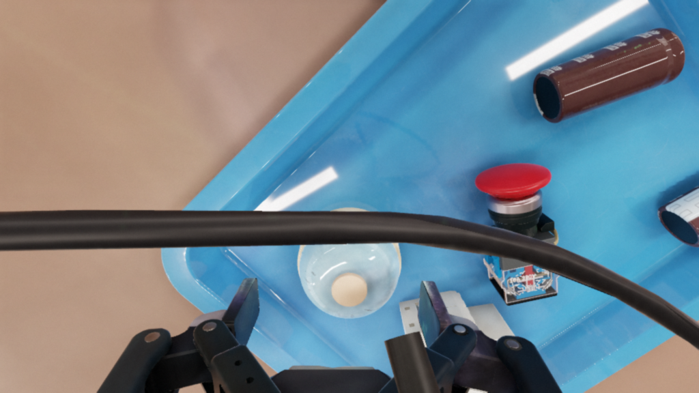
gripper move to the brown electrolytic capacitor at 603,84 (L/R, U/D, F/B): 134 mm to the right, 105 mm up, 11 mm forward
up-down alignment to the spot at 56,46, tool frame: 126 mm up
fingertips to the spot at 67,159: 186 mm
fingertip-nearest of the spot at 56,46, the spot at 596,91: the spot at 596,91
